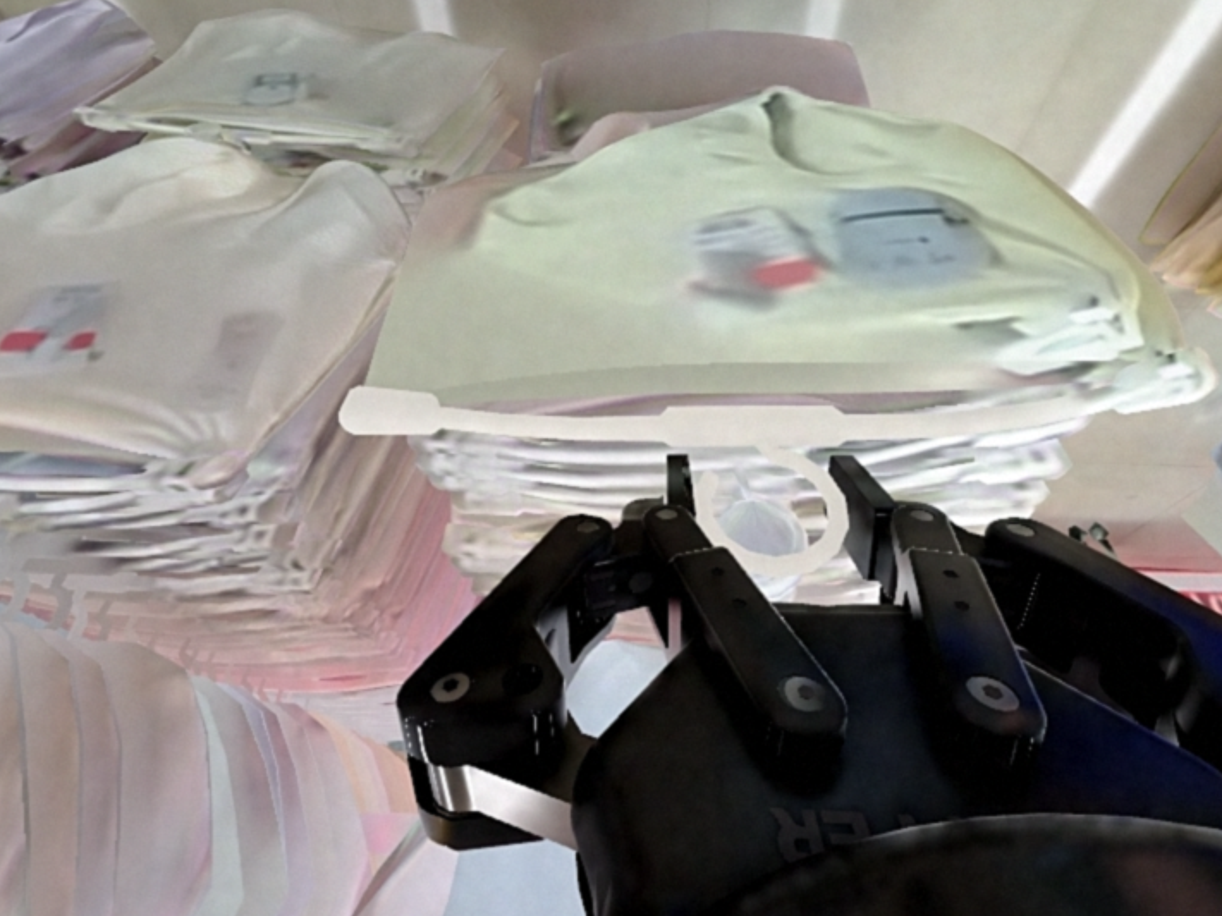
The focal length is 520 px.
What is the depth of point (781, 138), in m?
0.302
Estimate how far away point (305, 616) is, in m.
0.334
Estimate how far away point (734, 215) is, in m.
0.252
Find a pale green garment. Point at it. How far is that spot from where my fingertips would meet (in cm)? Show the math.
Where the fingertips would meet: at (759, 481), depth ≈ 16.9 cm
Pale green garment: at (655, 282), depth ≈ 21.9 cm
Ahead = object depth − fingertip depth = 21.9 − 16.9 = 5.0 cm
Right of the fingertips ≈ -3.1 cm
Down from the fingertips ≈ -7.8 cm
Distance = √(ahead² + right² + down²) = √(5.0² + (-3.1)² + (-7.8)²) = 9.8 cm
